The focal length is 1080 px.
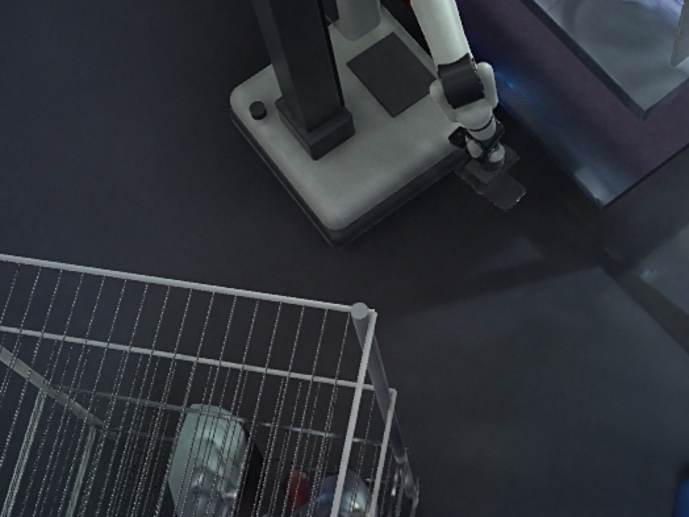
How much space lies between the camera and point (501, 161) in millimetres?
2336

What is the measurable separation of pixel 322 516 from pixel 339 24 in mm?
1029

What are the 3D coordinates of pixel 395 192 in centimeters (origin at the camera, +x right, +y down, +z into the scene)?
(12.4, -16.1, 265.4)

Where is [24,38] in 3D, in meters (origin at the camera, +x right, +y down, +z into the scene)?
(-0.907, -0.622, 3.086)

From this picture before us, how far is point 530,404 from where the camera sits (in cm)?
252.1

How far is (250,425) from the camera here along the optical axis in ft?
8.461

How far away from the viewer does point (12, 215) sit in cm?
287.2

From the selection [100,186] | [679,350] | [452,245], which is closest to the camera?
[679,350]

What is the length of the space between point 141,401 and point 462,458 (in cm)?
77.8

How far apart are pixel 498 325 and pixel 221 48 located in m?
1.104

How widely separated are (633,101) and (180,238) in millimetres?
1299

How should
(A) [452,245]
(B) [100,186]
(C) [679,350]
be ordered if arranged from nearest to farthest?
(C) [679,350] → (A) [452,245] → (B) [100,186]

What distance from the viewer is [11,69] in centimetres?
305.2

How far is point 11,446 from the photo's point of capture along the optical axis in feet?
8.619

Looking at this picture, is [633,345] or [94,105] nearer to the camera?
[633,345]

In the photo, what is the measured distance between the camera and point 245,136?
2.798m

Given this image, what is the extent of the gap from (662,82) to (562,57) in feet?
2.364

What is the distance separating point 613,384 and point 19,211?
1.587m

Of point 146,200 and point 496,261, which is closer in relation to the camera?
point 496,261

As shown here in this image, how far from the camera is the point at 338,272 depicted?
2703mm

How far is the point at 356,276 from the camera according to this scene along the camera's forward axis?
2694 mm

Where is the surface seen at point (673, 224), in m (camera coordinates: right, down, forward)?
(0.813, -0.084, 2.652)

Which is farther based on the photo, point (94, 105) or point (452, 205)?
point (94, 105)
